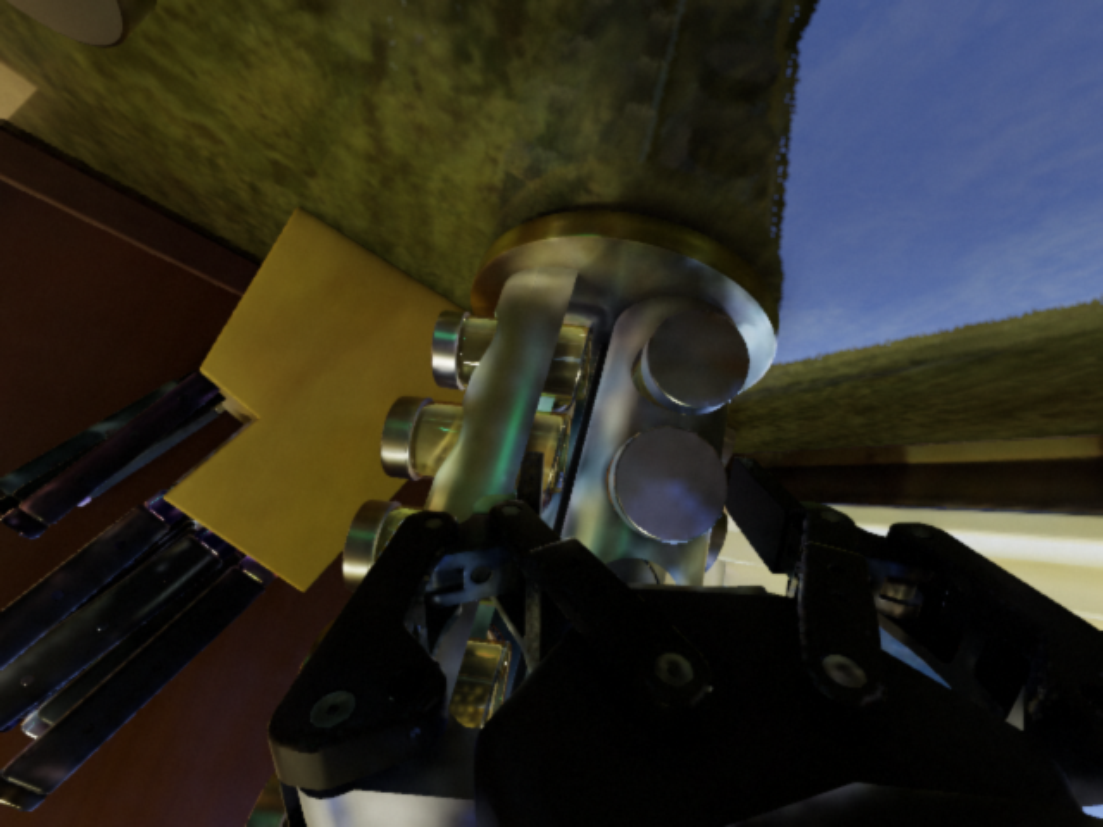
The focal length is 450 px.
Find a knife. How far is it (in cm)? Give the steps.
Pixel: (43, 662)
Endpoints: (90, 601), (119, 640)
Span in the image = sqrt((119 - 90)**2 + (640 - 601)**2) = 49 px
Physical span ~ 2.3 cm
Distance = focal length * physical span / span in the image = 450 * 2.3 / 49 = 21.1 cm
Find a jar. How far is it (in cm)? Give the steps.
Pixel: (428, 441)
Endpoints: (421, 477), (446, 401)
Span in the image = sqrt((446 - 421)**2 + (477 - 401)**2) = 80 px
Physical span ~ 4.0 cm
Distance = focal length * physical span / span in the image = 450 * 4.0 / 80 = 22.5 cm
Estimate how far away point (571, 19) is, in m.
0.152
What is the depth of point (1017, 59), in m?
0.132
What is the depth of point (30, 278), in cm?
28.5
